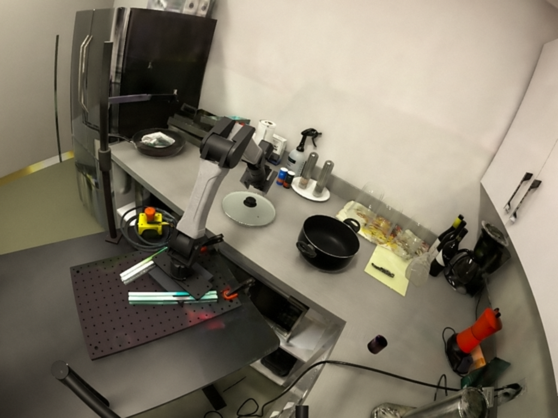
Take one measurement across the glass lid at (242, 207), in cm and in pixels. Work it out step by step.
Physical size ≈ 24.2 cm
Edge pixels: (221, 202), (275, 215)
Size in pixels = sqrt((275 - 221)^2 + (215 - 202)^2) = 56 px
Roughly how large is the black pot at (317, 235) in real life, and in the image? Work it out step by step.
Physical size ≈ 25.3 cm
Edge pixels: (297, 239), (359, 247)
Size in pixels = sqrt((359 - 297)^2 + (247 - 239)^2) = 63 px
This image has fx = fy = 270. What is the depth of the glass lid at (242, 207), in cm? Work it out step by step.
Depth = focal length * physical size / size in pixels = 270 * 24.2 / 56 = 116.7 cm
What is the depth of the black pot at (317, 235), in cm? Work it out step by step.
Depth = focal length * physical size / size in pixels = 270 * 25.3 / 63 = 108.4 cm
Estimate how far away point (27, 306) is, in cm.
47.1
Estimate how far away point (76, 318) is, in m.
0.53
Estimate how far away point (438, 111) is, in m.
1.07
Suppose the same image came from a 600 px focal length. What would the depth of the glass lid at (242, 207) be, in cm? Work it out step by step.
Depth = focal length * physical size / size in pixels = 600 * 24.2 / 56 = 259.3 cm
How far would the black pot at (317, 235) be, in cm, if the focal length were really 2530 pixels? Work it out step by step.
Depth = focal length * physical size / size in pixels = 2530 * 25.3 / 63 = 1016.0 cm
